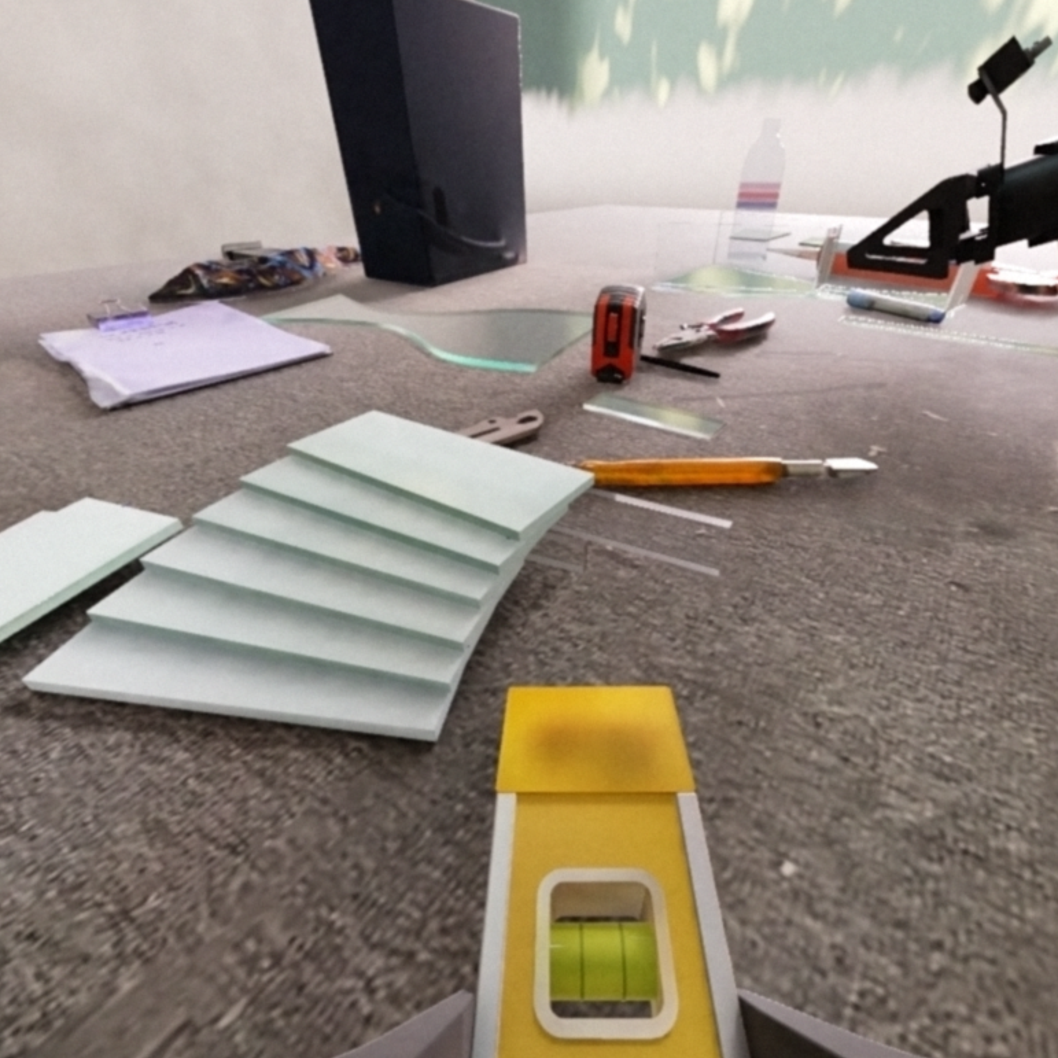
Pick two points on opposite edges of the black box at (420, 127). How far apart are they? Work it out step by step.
Physical size ≈ 28.1 cm
Opposite edges: (337, 145), (521, 107)
Apparent size = sqrt((521 - 337)^2 + (145 - 107)^2) = 188 px
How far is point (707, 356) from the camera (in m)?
0.509
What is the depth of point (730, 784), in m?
0.164
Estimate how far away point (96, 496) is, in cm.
30.3
